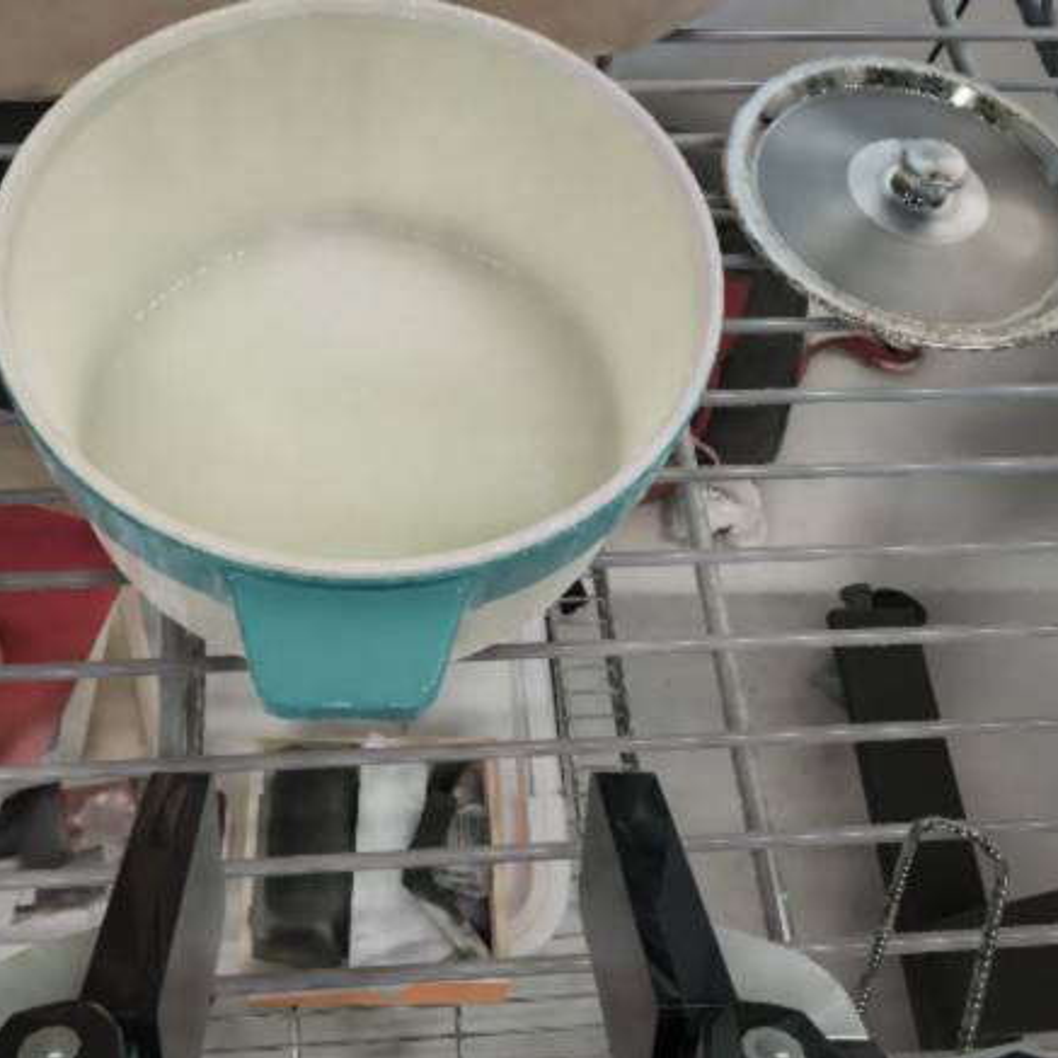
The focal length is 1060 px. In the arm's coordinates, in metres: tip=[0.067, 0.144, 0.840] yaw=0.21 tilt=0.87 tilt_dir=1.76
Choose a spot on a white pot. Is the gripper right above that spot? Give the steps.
White pot: at (296, 320)
Going straight down, the gripper lands at: (350, 1026)
Offset right in the image ≈ -0.020 m
Offset up in the image ≈ 0.128 m
Image right, in the arm's axes = (cos(yaw), sin(yaw)) = (cos(0.21), sin(0.21)) = (0.978, 0.208)
Image up, in the arm's axes = (-sin(yaw), cos(yaw)) = (-0.208, 0.978)
Move = offset right * image right + offset up * image up = -0.020 * (0.978, 0.208) + 0.128 * (-0.208, 0.978) = (-0.046, 0.121) m
Goal = tip + move = (0.067, 0.144) + (-0.046, 0.121) = (0.021, 0.265) m
Length of the move = sqrt((-0.046)^2 + 0.121^2) = 0.129 m
Lined up (within 0.02 m)? 0.129 >= 0.02, so no
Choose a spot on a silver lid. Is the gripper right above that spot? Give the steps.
Silver lid: at (853, 175)
Going straight down, the gripper lands at: (350, 1026)
Offset right in the image ≈ 0.119 m
Offset up in the image ≈ 0.177 m
Image right, in the arm's axes = (cos(yaw), sin(yaw)) = (cos(0.21), sin(0.21)) = (0.978, 0.208)
Image up, in the arm's axes = (-sin(yaw), cos(yaw)) = (-0.208, 0.978)
Move = offset right * image right + offset up * image up = 0.119 * (0.978, 0.208) + 0.177 * (-0.208, 0.978) = (0.080, 0.198) m
Goal = tip + move = (0.067, 0.144) + (0.080, 0.198) = (0.147, 0.342) m
Length of the move = sqrt(0.080^2 + 0.198^2) = 0.214 m
Lined up (within 0.02 m)? 0.214 >= 0.02, so no
